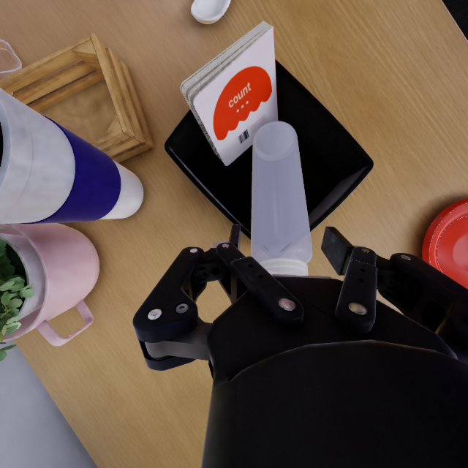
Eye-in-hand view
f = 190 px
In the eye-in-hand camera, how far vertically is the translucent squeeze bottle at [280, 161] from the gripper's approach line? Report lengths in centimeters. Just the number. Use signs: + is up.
5.6

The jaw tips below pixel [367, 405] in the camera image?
no

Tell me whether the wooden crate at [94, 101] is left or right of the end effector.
left

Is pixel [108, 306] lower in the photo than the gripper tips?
yes

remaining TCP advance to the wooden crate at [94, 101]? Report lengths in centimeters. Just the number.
13.6

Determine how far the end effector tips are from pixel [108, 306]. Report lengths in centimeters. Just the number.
26.3

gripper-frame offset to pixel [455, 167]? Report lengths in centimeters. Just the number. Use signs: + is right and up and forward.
22.8, 4.3, 11.7

